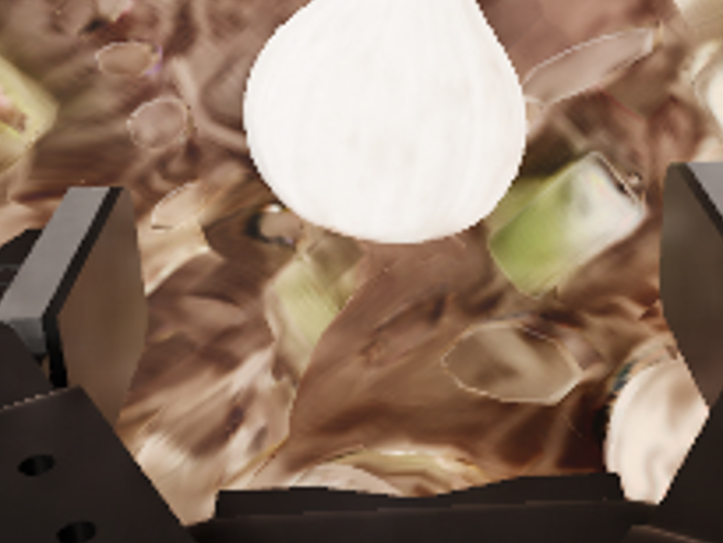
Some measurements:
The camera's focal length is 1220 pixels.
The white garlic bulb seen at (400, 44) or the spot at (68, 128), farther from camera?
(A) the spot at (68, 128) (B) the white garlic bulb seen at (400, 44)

A

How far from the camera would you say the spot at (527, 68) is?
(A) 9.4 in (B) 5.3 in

A

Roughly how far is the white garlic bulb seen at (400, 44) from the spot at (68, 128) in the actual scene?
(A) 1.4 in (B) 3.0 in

B

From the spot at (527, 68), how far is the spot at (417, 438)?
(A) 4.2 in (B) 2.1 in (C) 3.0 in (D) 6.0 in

C

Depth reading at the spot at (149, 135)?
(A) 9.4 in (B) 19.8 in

A

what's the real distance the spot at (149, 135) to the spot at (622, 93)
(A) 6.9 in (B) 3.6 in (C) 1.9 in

B

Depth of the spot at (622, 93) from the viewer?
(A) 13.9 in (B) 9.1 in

B

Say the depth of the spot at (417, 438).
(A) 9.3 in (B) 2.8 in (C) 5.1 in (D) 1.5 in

A

